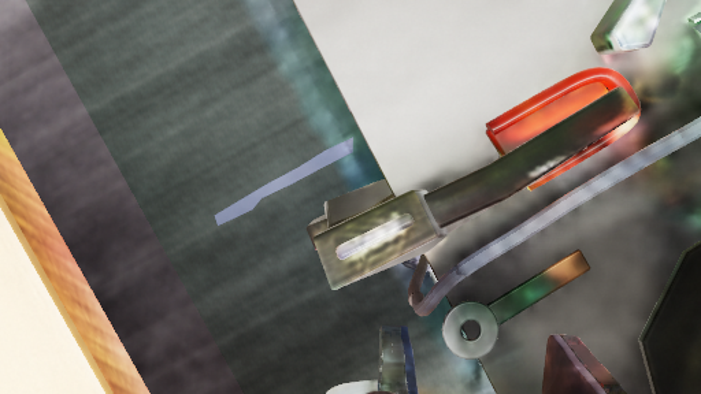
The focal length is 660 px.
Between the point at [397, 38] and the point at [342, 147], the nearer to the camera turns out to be the point at [397, 38].
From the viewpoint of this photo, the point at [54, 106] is 106.8 cm away.
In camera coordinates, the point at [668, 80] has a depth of 21.8 cm.
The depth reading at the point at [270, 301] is 107.3 cm.
